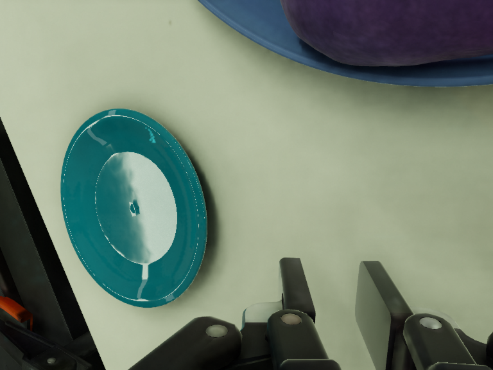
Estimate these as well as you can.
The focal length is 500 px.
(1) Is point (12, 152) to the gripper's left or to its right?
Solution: left
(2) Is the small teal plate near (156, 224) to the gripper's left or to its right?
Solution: left
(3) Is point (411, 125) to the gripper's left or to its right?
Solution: right
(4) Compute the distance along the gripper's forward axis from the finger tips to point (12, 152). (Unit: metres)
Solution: 0.236 metres
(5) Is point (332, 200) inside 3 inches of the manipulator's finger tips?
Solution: yes
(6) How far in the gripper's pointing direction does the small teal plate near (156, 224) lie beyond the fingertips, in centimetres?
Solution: 7.8 centimetres
